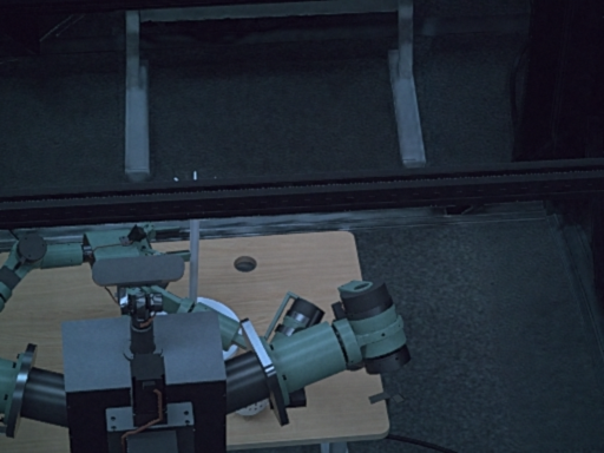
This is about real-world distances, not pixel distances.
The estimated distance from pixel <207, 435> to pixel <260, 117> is 2.40 meters.
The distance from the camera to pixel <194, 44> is 6.34 meters.
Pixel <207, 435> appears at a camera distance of 3.82 meters.
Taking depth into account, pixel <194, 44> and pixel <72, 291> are 1.71 meters apart.
